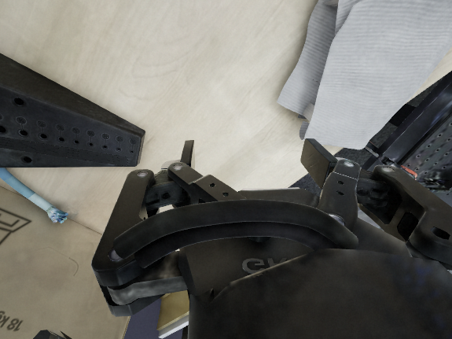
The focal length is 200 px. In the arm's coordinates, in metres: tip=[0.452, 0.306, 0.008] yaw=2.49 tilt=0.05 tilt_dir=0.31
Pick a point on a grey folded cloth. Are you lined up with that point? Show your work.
Grey folded cloth: at (374, 23)
Going straight down, the gripper lands at: (235, 106)
Gap right in the image ≈ 0.109 m
Gap up in the image ≈ 0.087 m
Image right, in the arm's axes = (cos(yaw), sin(yaw)) = (cos(2.49), sin(2.49)) = (-0.795, 0.606)
Image up, in the arm's axes = (-sin(yaw), cos(yaw)) = (-0.606, -0.795)
Move = gap right × image right + gap up × image up = 0.109 × (-0.795, 0.606) + 0.087 × (-0.606, -0.795) = (-0.139, -0.003) m
New position = tip + move = (0.452, 0.306) + (-0.139, -0.003) = (0.313, 0.303) m
Distance to move = √((-0.139)² + (-0.003)²) = 0.139 m
Lined up (within 0.02 m)? 0.139 ≥ 0.02, so no
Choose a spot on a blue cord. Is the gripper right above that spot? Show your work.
Blue cord: at (21, 188)
Going straight down, the gripper lands at: (235, 106)
Gap right in the image ≈ -0.321 m
Gap up in the image ≈ -0.124 m
Image right, in the arm's axes = (cos(yaw), sin(yaw)) = (cos(2.49), sin(2.49)) = (-0.795, 0.606)
Image up, in the arm's axes = (-sin(yaw), cos(yaw)) = (-0.606, -0.795)
Move = gap right × image right + gap up × image up = -0.321 × (-0.795, 0.606) + (-0.124) × (-0.606, -0.795) = (0.330, -0.096) m
New position = tip + move = (0.452, 0.306) + (0.330, -0.096) = (0.782, 0.210) m
Distance to move = √(0.330² + (-0.096)²) = 0.344 m
Lined up (within 0.02 m)? 0.344 ≥ 0.02, so no
